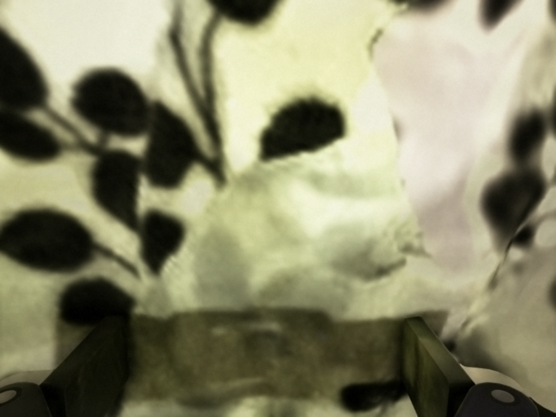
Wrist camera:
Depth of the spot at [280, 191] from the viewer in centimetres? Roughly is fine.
11 centimetres
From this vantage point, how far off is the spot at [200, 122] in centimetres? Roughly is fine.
11 centimetres
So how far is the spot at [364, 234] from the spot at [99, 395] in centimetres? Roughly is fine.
8 centimetres
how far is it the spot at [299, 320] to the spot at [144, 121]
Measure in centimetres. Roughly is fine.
7 centimetres
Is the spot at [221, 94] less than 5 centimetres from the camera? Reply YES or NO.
NO
